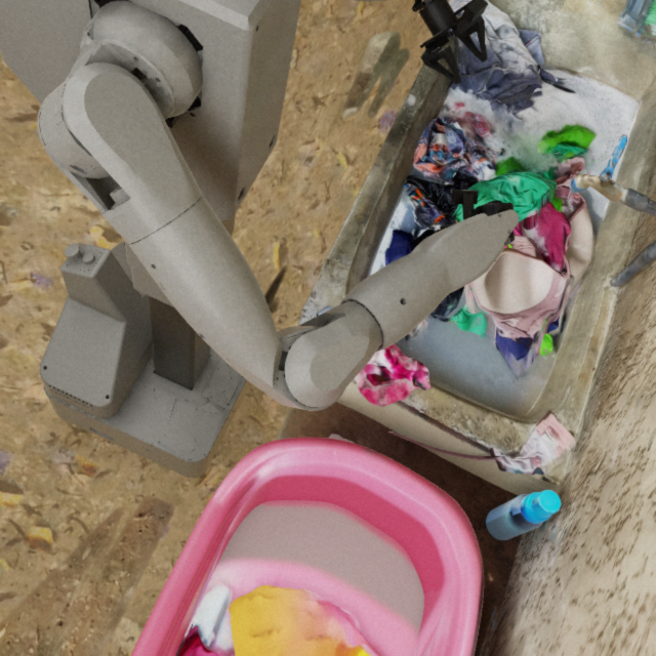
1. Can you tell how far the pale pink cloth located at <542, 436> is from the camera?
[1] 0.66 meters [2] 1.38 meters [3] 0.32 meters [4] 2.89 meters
[2]
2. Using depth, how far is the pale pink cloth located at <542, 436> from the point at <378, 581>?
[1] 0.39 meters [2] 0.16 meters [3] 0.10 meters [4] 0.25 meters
[1]
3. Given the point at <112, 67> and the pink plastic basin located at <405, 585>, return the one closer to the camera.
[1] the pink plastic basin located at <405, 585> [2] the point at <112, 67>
[2]
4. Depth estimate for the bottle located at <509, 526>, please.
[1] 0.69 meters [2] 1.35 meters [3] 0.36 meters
[2]
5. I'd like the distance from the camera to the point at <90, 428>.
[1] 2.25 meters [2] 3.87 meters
[1]
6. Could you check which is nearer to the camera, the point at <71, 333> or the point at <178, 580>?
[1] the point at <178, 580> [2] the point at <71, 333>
[1]
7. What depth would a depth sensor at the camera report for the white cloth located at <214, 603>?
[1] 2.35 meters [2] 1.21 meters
[2]
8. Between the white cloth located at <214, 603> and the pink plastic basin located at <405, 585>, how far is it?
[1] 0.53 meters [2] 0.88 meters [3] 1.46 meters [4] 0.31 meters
[4]
